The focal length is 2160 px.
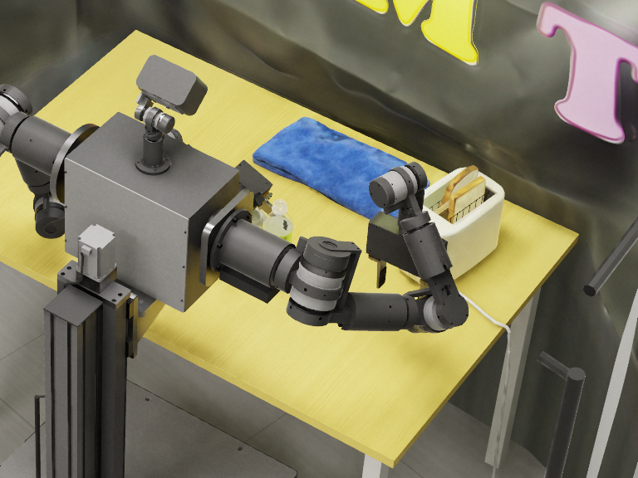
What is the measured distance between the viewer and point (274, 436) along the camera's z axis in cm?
527.0

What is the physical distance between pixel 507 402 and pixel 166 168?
4.459 ft

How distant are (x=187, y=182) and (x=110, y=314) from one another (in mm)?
290

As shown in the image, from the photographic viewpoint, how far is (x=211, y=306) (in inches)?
178.23

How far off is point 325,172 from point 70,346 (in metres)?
0.952

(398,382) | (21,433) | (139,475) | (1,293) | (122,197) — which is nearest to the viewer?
(122,197)

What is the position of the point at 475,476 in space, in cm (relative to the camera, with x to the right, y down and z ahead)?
(37.9, 57.7, 522.3)

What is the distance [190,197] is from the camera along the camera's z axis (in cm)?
402.7

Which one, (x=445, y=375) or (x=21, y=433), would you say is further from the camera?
(x=21, y=433)

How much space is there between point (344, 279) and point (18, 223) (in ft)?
3.103

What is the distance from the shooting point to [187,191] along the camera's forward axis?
158.98 inches

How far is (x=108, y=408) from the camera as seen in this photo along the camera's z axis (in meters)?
4.255

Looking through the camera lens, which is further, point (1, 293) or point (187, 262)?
point (1, 293)

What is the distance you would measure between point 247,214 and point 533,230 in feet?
3.010

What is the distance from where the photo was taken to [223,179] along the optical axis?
160.22 inches

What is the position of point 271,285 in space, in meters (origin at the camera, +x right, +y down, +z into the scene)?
(-0.089, 0.088, 4.037)

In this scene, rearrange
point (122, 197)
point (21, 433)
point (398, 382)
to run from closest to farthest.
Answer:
point (122, 197) → point (398, 382) → point (21, 433)

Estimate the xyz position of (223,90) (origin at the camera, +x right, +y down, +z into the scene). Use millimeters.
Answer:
(-223, -349, 5047)

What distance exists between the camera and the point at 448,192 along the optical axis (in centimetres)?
456.1

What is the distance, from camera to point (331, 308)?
400.9 cm

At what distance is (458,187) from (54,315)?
3.247 feet

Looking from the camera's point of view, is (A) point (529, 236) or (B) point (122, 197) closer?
(B) point (122, 197)

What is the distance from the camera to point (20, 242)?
182.06 inches
